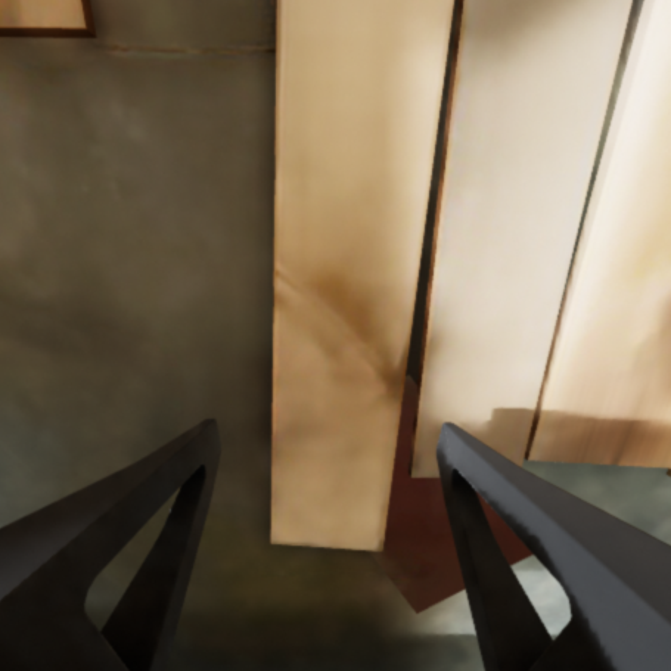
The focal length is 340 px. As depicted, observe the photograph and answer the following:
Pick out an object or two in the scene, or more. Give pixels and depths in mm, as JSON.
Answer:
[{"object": "light wooden slat", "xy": [353, 83], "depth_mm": 121}]

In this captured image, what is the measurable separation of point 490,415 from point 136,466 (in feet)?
0.425

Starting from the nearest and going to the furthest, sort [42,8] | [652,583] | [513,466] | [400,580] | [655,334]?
1. [652,583]
2. [513,466]
3. [42,8]
4. [655,334]
5. [400,580]

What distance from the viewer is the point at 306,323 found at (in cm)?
13.4

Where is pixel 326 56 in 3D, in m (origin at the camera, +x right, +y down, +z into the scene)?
(-0.003, -0.086, 0.120)

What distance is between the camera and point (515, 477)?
72 millimetres

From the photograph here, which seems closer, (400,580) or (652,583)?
(652,583)

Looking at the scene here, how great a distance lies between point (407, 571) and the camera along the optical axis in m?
0.162

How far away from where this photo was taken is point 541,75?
4.81 inches

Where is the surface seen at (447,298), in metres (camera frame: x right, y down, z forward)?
(0.042, -0.011, 0.134)

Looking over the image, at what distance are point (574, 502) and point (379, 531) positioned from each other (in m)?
0.110

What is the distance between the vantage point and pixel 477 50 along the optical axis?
120 mm

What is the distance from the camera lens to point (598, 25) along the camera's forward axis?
120mm

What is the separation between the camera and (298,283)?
13.1 cm

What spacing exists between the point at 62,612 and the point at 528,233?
0.518 feet

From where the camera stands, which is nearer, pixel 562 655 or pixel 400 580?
pixel 562 655

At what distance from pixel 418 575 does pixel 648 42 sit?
8.88 inches

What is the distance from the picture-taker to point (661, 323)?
0.453ft
